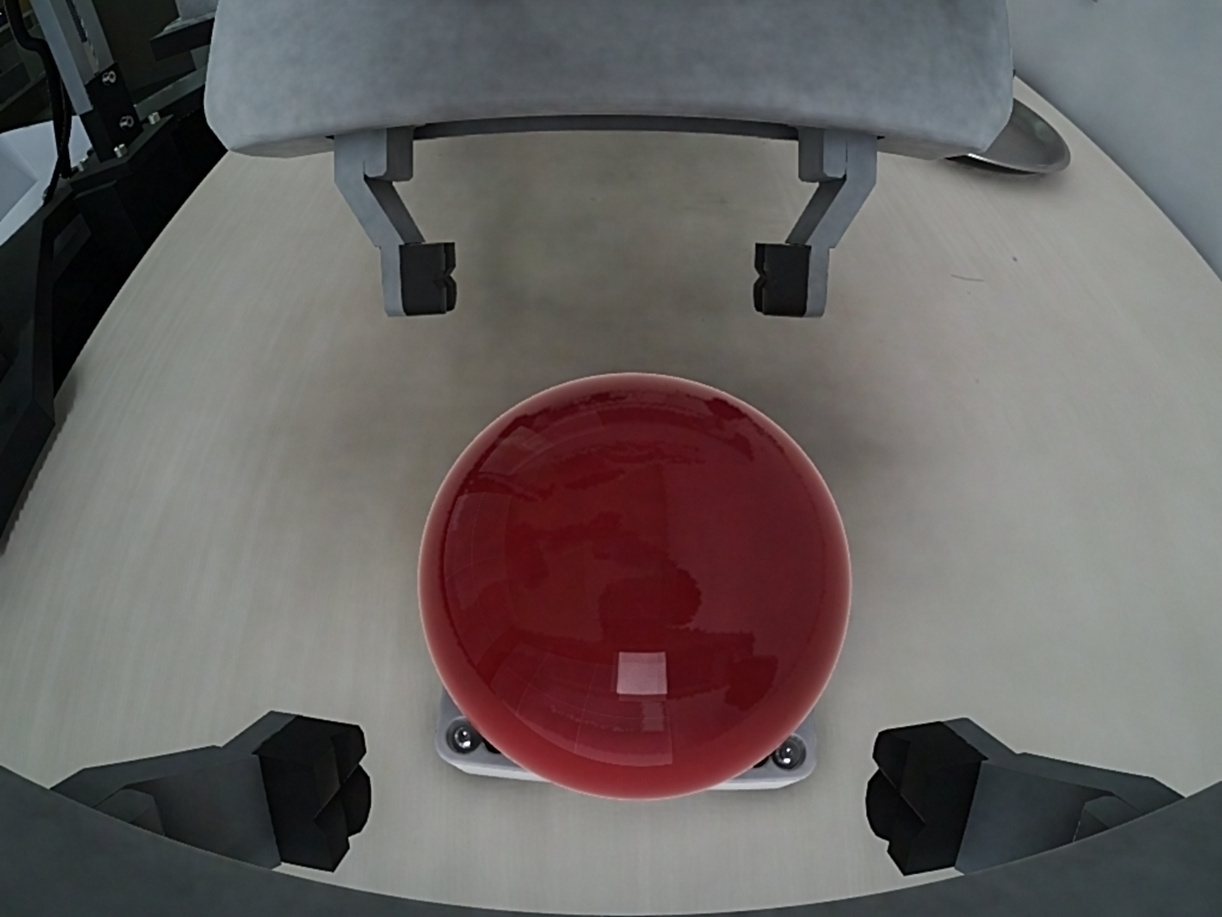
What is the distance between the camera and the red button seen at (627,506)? approx. 0.096 metres
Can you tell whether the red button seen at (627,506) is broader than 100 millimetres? no
